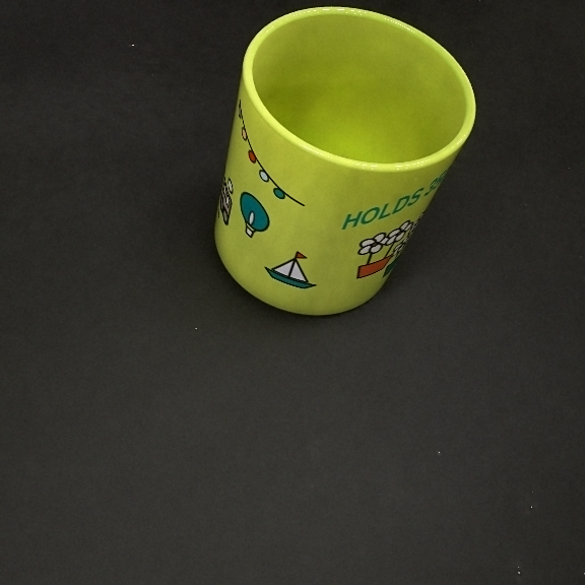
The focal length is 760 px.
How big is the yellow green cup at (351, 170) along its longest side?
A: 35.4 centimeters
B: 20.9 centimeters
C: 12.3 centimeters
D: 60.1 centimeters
C: 12.3 centimeters
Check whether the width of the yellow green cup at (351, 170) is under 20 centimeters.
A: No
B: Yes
B: Yes
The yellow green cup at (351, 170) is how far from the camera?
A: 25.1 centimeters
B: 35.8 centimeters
A: 25.1 centimeters
